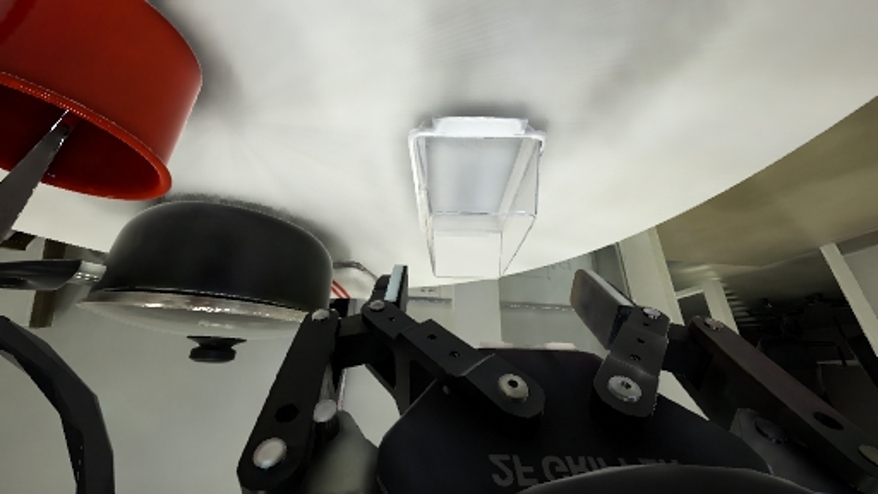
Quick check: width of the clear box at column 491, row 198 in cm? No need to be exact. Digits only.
8
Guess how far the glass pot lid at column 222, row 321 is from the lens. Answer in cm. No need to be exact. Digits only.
30
